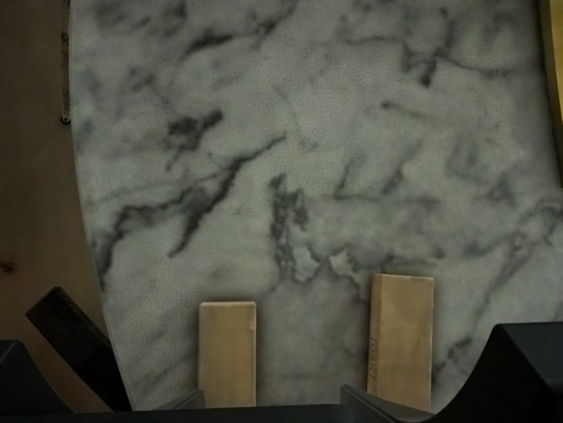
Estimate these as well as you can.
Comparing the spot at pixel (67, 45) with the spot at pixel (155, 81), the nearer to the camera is the spot at pixel (155, 81).
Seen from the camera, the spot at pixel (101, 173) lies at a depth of 20.6 centimeters.
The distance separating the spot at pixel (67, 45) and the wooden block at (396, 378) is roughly 76.2 centimeters.
